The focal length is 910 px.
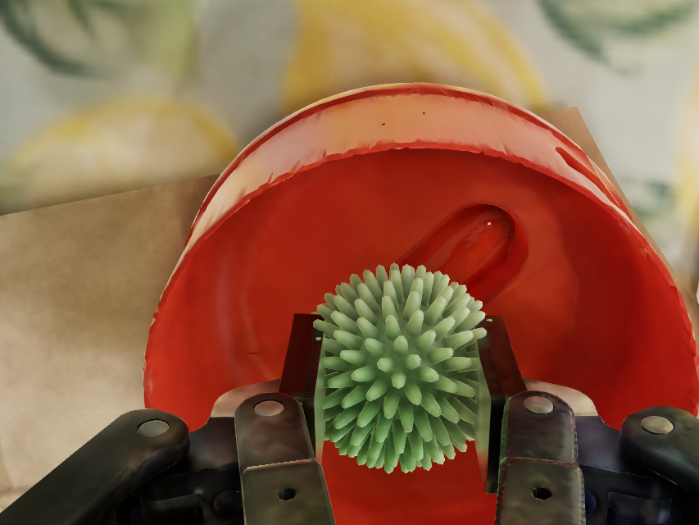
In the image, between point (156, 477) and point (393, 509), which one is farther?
point (393, 509)

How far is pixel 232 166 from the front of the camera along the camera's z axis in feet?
0.722

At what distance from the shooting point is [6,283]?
25.2 centimetres

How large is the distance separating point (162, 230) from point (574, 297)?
0.114 metres

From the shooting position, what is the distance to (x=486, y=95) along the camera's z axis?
213 mm

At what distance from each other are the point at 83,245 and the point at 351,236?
7.6 centimetres

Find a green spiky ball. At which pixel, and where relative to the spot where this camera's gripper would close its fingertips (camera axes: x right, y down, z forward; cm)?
(418, 399), offset (0.2, 0.6, -2.7)

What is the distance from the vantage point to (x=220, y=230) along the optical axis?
0.233 meters

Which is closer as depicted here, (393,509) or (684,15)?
(684,15)

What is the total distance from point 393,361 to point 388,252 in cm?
6.2

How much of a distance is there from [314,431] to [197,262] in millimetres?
80

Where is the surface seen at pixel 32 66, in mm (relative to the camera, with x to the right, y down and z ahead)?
(-84, -52, 242)

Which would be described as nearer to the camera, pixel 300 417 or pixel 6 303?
pixel 300 417

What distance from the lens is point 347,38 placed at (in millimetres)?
236

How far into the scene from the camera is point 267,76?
9.47 inches

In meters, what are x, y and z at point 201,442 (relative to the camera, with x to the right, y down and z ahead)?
(-0.025, 0.031, 0.156)

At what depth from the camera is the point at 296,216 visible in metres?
0.237

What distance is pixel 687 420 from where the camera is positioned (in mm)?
149
